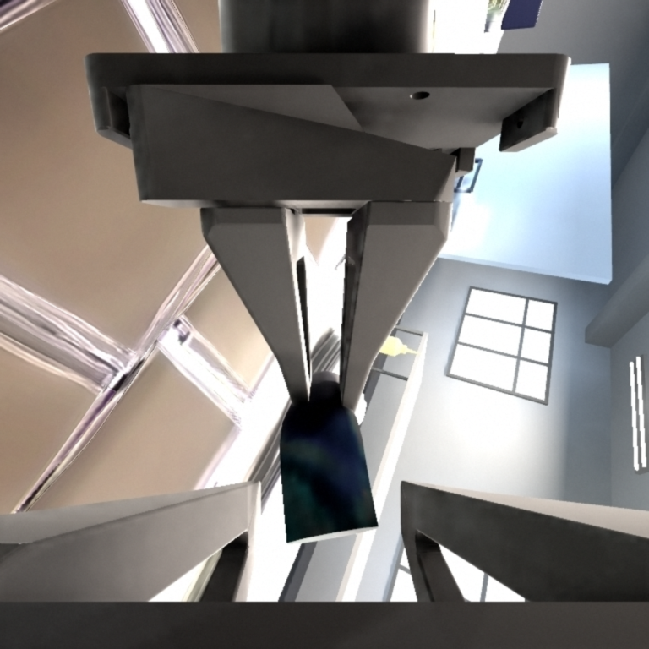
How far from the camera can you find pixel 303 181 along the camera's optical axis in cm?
7.0

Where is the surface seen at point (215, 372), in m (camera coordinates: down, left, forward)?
(0.063, 0.143, 0.424)

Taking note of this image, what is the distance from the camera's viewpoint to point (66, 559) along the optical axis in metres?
0.03

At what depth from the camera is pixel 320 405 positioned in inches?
4.18

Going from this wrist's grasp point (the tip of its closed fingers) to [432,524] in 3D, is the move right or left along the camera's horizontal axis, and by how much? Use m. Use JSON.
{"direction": "right", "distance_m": 0.020}

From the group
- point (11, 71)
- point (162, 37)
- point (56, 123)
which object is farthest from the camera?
point (162, 37)

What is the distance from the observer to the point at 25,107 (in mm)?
192

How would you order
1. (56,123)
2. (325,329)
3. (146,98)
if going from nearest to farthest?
1. (146,98)
2. (56,123)
3. (325,329)

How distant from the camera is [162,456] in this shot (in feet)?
1.20

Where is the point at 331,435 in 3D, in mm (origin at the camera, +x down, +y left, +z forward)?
(32, -2, 94)

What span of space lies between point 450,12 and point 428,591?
5.041 feet

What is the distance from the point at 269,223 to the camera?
7.1 cm

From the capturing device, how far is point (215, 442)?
0.45 metres

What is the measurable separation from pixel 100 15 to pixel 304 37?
0.830 feet

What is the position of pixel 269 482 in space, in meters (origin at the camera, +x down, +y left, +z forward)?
(0.282, 0.097, 0.575)

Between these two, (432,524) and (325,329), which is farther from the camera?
(325,329)

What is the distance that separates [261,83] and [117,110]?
32 mm

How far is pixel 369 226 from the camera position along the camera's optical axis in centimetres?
7.1

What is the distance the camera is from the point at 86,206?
9.27 inches

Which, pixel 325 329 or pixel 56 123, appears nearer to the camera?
pixel 56 123

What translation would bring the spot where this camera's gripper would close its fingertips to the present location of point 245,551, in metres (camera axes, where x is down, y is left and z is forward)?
(0.002, 0.020, -0.016)

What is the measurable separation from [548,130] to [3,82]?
0.27 metres

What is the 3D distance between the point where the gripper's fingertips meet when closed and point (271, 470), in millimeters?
540

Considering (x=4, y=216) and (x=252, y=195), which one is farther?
(x=4, y=216)

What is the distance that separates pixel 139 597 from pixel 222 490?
0.087ft

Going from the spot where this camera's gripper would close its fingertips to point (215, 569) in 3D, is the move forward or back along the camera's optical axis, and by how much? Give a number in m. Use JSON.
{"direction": "back", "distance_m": 0.020}

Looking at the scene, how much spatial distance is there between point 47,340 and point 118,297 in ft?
0.19
